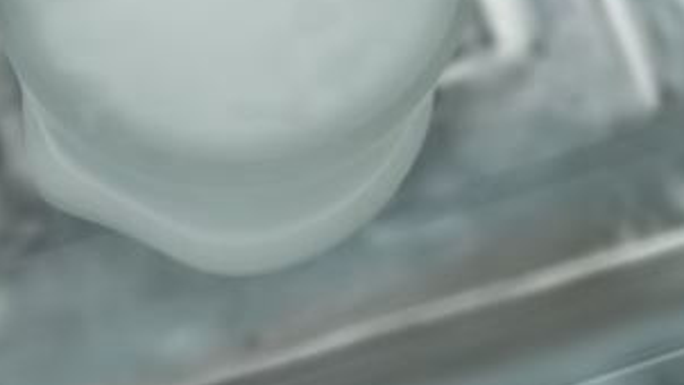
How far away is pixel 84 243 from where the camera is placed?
14.0 centimetres

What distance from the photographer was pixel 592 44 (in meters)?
0.157

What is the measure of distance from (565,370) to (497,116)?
0.134ft

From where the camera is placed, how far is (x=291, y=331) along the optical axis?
14.0 cm

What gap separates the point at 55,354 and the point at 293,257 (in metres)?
0.036

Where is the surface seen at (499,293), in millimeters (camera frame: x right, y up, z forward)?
(22, -14, 145)

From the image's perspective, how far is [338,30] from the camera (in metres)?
0.104

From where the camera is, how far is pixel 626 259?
14.9 cm

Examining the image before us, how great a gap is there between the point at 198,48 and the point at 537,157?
6.6 cm

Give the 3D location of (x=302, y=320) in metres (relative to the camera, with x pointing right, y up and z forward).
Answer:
(-0.006, -0.018, 0.141)

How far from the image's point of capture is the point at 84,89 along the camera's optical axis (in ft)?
0.324

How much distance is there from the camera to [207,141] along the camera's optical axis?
0.325 ft

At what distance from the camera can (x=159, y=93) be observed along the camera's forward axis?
0.100 metres

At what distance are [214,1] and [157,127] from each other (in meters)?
0.015

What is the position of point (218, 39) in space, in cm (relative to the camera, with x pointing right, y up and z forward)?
(-1.2, 1.5, 10.2)

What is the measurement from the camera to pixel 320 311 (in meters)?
0.142
